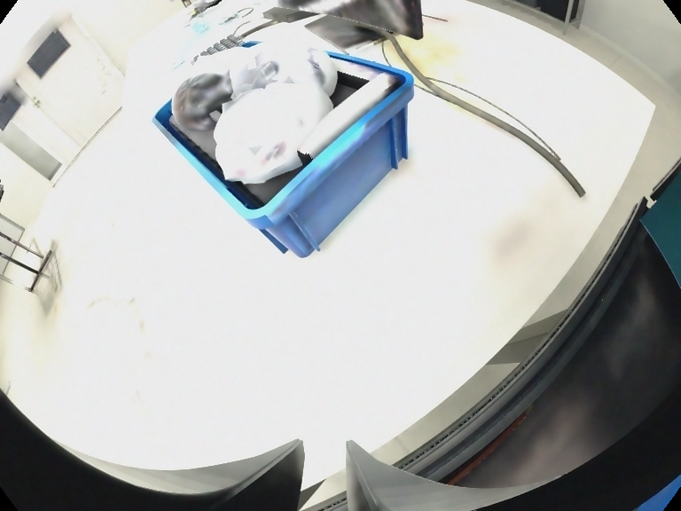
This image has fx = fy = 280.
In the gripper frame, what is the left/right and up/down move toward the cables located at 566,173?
Right 22.7cm, then up 11.9cm.

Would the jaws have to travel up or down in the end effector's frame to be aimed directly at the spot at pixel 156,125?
Up.

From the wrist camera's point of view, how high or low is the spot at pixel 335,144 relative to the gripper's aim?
Up 11.9cm.

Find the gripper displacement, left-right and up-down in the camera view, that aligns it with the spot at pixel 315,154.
Left 1.0cm, then up 11.2cm.

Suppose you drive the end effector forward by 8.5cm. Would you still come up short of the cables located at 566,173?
Yes.

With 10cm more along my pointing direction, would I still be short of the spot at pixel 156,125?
Yes.

